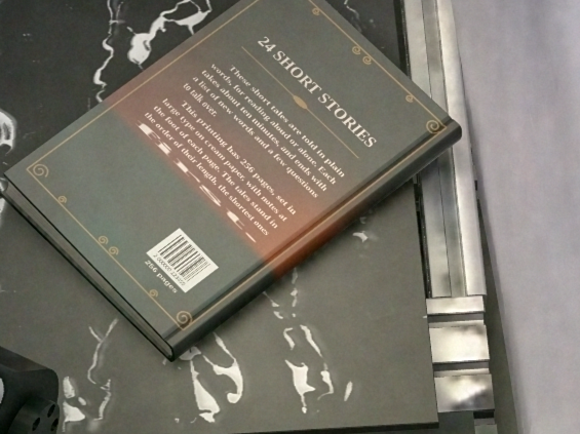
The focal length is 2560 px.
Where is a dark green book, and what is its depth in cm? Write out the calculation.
Pixel: (291, 117)
Endpoints: (80, 273), (374, 46)
Size in the image = sqrt((374 - 80)^2 + (273 - 46)^2) = 371 px
Real size ≈ 20.9 cm
Depth = focal length * real size / size in the image = 2560 * 20.9 / 371 = 144.2 cm
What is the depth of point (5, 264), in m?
1.35
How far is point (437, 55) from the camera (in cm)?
147.0
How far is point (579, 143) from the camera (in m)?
0.96
